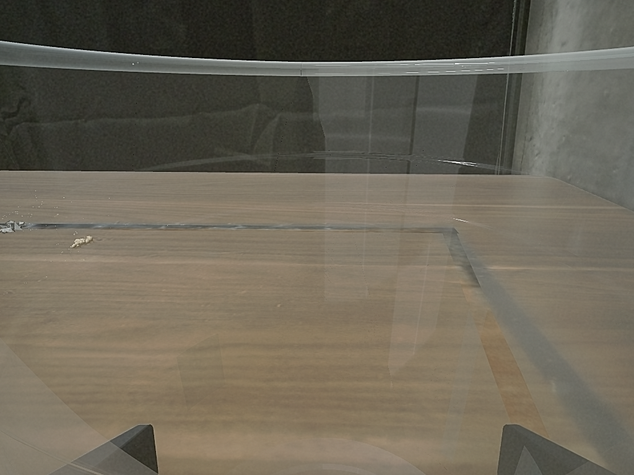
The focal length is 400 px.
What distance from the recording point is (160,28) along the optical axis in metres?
0.595

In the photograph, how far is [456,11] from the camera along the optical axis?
23.58 inches

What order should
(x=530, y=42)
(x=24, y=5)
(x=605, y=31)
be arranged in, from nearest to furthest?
(x=605, y=31) → (x=24, y=5) → (x=530, y=42)

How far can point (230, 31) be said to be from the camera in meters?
0.601

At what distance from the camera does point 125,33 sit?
595mm

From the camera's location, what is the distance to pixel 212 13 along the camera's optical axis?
1.938ft

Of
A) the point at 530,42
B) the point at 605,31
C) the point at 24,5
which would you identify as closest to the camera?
the point at 605,31

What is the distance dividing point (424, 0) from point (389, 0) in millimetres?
52

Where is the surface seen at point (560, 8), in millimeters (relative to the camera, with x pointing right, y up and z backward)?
(370, 348, -616)

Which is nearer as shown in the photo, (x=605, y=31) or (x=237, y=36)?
(x=605, y=31)

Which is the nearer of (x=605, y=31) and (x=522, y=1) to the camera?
(x=605, y=31)

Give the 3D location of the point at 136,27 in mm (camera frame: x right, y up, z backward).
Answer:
(-265, 308, -594)

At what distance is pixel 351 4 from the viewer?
592 millimetres

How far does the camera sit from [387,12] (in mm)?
600

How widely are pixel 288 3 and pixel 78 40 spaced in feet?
1.029

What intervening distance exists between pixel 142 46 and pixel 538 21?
2.106 ft

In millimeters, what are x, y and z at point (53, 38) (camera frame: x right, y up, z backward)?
(-385, 291, -591)

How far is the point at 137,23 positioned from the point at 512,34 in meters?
0.555

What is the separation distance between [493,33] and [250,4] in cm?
36.7

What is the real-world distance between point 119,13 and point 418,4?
1.430 feet

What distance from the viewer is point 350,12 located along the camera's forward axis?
59.5 centimetres

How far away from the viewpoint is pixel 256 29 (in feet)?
1.976
